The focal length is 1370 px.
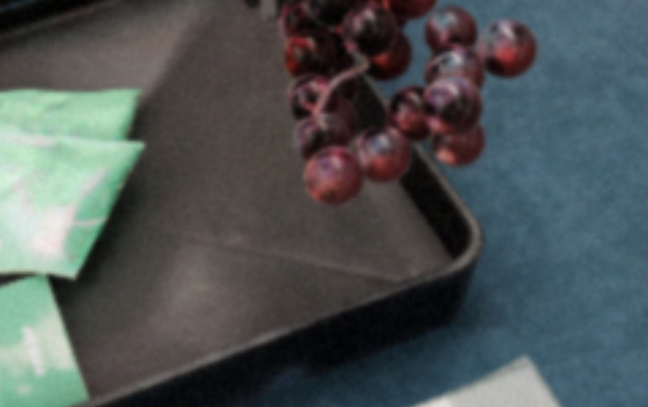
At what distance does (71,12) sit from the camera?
26.82 inches

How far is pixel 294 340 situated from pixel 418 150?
10.2 centimetres

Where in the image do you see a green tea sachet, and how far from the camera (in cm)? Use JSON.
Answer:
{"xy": [6, 215], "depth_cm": 57.5}

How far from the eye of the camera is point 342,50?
48.9 cm

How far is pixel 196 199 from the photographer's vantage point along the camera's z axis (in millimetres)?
590

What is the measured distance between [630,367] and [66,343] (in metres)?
0.21

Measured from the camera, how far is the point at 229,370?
49.1 centimetres

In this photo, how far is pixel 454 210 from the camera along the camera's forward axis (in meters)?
0.53

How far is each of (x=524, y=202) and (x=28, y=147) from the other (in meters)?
0.22

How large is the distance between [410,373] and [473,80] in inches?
4.89

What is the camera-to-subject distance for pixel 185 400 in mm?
495

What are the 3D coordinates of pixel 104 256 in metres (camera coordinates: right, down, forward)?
(-0.092, 0.022, 0.572)

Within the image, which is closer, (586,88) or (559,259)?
(559,259)

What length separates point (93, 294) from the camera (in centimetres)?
55.6

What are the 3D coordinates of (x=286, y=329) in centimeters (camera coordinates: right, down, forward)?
(-1.4, 4.5, 49.1)

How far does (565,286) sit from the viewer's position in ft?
1.79
